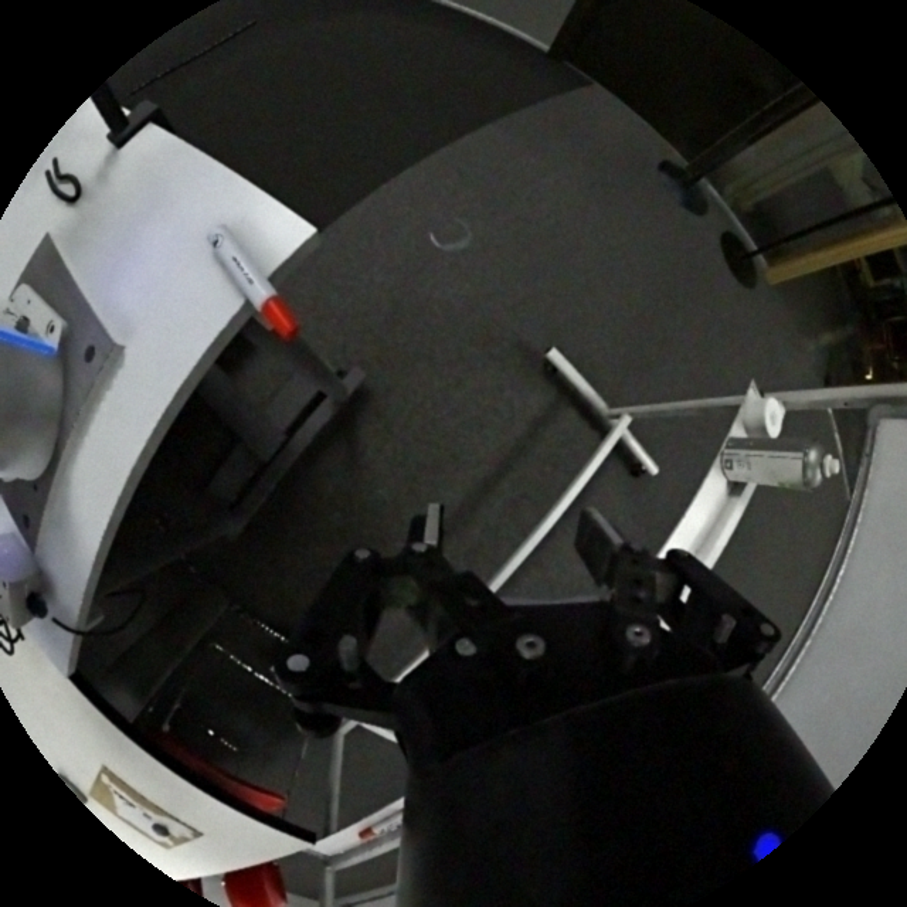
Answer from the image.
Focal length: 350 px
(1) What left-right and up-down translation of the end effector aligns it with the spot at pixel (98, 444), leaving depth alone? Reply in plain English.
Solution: Needs 13.0 in left and 1.3 in up to point at the spot at pixel (98, 444).
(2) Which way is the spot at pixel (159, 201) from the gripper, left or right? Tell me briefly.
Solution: Left, no doubt.
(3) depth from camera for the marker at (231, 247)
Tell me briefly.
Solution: Approximately 7.4 in.
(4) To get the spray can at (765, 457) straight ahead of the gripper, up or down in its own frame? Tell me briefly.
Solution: The gripper should go down.
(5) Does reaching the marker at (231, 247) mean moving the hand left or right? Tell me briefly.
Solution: Going by the photo, left.
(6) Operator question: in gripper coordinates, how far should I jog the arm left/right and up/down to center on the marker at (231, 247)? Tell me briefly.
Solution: Go 7.4 in left and 6.7 in up.
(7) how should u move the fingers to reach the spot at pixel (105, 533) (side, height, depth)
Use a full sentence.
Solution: Move the gripper 13.2 in left, 1.8 in down and 0.7 in forward.
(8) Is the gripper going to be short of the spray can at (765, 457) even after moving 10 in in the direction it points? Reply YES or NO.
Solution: NO
